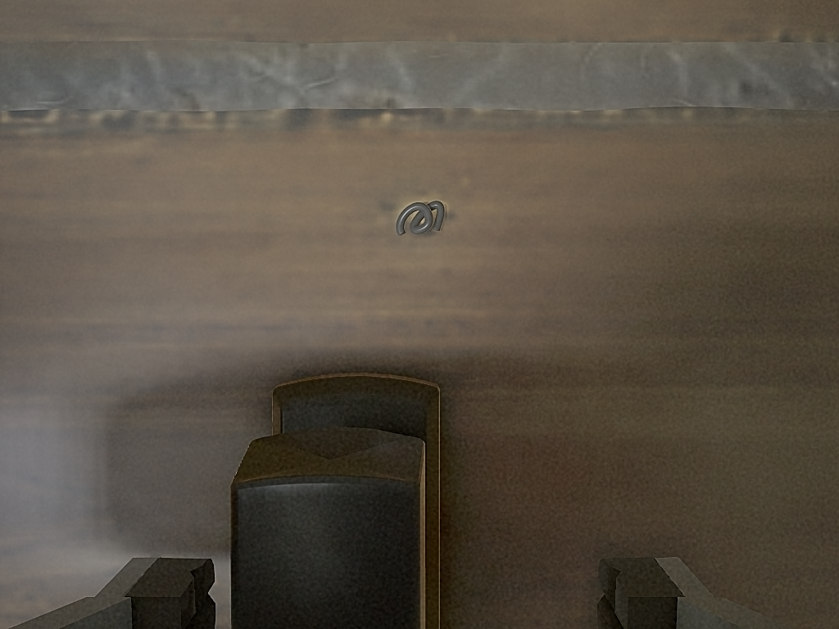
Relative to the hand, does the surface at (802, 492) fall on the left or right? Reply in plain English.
Right, no doubt.

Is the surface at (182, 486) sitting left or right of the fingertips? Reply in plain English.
Confirmed: left.

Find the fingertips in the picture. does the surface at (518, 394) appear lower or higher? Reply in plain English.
In the picture, the surface at (518, 394) appears higher than the fingertips.

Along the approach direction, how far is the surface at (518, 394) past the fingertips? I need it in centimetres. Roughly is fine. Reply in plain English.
Still 3 centimetres.

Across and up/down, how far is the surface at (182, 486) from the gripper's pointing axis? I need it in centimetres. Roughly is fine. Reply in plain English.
It's 5 centimetres left and 1 centimetre up.

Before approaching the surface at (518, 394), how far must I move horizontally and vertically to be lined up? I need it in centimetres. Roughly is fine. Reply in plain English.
Just 3 centimetres right and 3 centimetres up.

